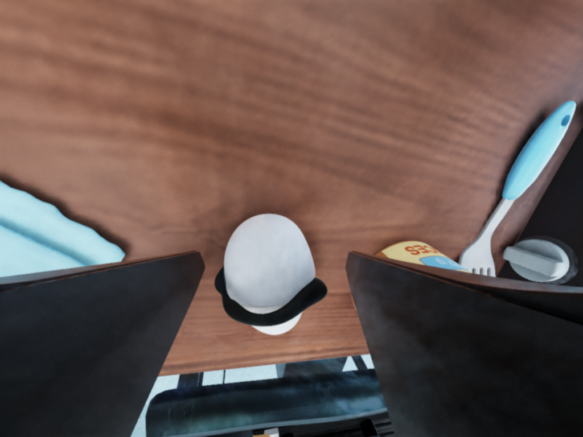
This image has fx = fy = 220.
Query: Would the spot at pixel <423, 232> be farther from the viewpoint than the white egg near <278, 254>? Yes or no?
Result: Yes
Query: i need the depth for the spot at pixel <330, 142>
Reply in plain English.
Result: Roughly 99 millimetres from the viewpoint.
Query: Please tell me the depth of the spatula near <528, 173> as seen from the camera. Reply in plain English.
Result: Depth: 122 millimetres.
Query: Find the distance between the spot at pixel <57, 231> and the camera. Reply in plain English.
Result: Maybe 85 millimetres.
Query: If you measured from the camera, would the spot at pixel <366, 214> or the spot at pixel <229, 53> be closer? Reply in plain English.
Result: Going with the spot at pixel <229, 53>.
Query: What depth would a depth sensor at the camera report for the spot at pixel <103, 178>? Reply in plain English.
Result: About 85 millimetres.
